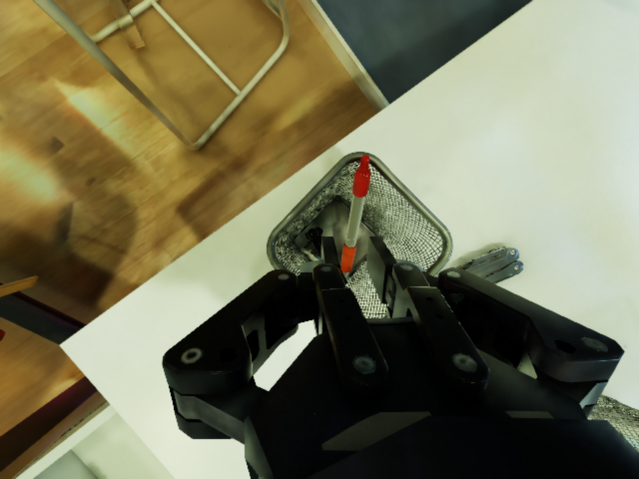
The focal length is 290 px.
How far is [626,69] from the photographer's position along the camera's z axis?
0.322 meters

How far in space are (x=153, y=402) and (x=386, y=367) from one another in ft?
1.016

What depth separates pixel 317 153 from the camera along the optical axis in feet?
3.358

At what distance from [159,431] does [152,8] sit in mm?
1231

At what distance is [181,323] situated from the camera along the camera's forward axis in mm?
287

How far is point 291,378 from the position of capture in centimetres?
7.7

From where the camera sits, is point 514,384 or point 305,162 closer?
point 514,384

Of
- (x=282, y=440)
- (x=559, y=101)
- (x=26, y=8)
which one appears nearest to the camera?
(x=282, y=440)

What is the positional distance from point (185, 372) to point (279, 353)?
237mm

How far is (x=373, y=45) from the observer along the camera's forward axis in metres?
0.833

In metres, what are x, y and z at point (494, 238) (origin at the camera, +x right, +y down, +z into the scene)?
(0.190, -0.002, 0.314)

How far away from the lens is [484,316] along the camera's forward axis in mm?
117

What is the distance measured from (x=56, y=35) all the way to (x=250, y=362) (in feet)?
4.516

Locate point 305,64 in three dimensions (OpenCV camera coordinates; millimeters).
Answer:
(-50, -610, 1010)

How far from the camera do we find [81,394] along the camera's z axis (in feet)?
2.053

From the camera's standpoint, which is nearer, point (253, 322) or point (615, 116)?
point (253, 322)

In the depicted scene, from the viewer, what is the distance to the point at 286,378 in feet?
0.254

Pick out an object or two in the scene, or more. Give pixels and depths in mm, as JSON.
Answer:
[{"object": "wire mesh basket", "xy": [335, 227], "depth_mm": 295}, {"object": "pen", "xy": [362, 184], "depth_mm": 194}]
